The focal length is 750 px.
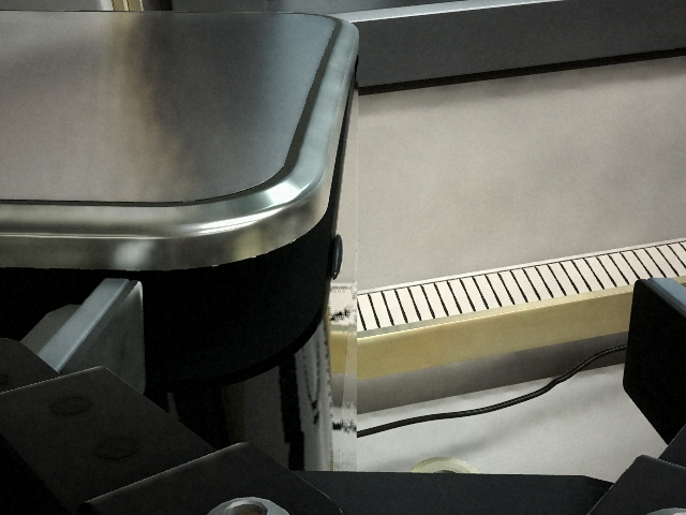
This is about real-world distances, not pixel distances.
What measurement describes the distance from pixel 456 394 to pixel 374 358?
196 millimetres

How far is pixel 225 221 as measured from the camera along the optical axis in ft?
0.41

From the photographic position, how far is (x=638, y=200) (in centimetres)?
72.0

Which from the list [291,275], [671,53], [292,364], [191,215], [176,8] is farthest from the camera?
[671,53]

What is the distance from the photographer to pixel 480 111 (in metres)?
0.62

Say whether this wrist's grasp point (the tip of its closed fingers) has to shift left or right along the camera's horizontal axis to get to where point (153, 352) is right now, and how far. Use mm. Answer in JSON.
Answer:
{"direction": "left", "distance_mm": 44}

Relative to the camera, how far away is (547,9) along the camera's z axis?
22.19 inches

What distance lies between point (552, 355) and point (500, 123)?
31.5 cm

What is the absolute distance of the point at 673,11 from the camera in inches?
23.22

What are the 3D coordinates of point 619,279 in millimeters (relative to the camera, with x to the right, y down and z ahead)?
(262, 21, 709)

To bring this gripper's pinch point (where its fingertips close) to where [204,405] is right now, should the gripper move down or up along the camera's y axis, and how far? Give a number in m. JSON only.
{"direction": "down", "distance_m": 0.019}

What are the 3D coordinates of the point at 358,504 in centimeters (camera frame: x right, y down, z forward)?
(0.1, 2.1, 6.4)

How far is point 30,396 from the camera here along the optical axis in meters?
0.07

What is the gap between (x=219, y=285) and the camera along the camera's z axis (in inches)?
6.50

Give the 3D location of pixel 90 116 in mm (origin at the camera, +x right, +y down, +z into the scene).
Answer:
(-58, -32, 172)

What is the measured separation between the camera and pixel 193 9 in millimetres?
503

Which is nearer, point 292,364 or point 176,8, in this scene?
point 292,364

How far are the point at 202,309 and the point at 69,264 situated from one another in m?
0.04

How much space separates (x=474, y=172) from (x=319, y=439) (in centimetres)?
51.1

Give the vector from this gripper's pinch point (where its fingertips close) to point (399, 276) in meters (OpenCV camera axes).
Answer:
(0.046, 0.009, 0.562)

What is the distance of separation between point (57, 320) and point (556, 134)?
593 millimetres

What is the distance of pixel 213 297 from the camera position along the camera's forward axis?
0.531ft

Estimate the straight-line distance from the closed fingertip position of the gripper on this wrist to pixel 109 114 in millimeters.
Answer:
79

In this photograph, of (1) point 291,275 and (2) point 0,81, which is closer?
(1) point 291,275

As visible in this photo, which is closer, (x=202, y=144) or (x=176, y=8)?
(x=202, y=144)

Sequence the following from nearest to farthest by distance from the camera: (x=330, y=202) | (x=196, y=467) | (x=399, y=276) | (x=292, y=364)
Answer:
1. (x=196, y=467)
2. (x=292, y=364)
3. (x=330, y=202)
4. (x=399, y=276)

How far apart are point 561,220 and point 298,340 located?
1.980 feet
